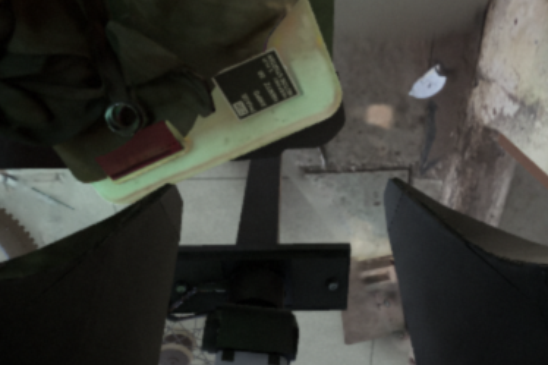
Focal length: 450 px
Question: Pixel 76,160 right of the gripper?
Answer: nope

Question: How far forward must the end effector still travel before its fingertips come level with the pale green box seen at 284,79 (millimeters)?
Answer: 161

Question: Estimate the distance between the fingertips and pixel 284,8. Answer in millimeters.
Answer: 186

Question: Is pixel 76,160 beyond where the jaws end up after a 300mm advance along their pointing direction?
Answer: nope

